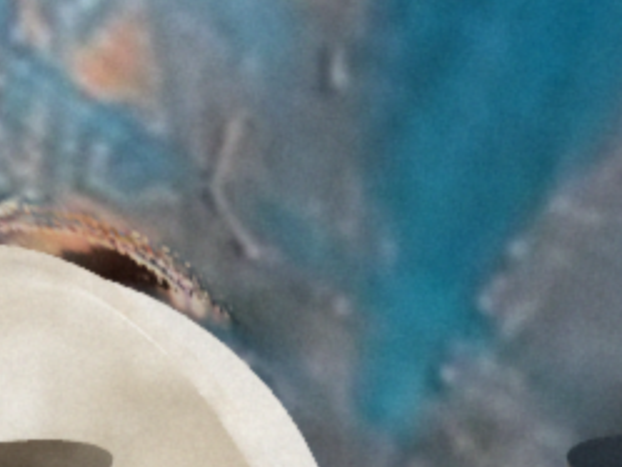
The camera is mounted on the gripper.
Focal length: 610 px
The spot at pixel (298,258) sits 11 cm from the camera.
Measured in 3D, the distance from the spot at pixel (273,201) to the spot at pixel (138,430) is 6 cm.
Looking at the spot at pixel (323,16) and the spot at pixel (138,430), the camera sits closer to the spot at pixel (323,16).
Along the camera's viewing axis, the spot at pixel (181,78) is 11 cm out.
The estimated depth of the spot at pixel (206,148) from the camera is 11 cm.
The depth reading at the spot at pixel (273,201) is 11 cm.
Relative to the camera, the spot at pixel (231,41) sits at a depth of 10 cm.
